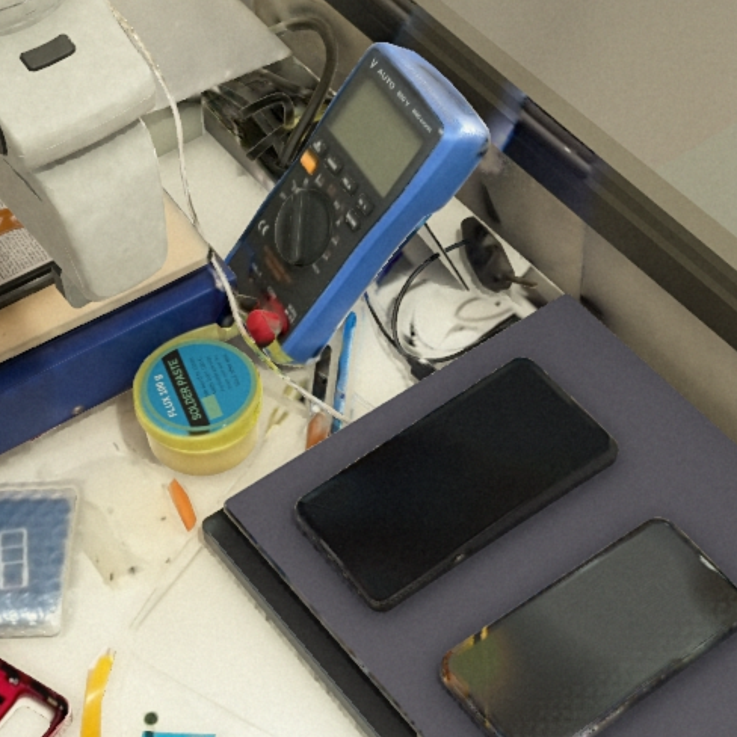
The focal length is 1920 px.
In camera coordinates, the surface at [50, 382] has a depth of 996 mm.
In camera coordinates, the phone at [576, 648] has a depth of 905 mm.
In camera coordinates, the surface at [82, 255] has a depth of 764 mm.
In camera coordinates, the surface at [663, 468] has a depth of 987 mm.
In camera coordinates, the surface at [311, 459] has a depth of 991 mm.
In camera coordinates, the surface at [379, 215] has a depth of 1003 mm.
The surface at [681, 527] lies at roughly 963 mm from the camera.
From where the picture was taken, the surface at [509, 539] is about 959 mm away.
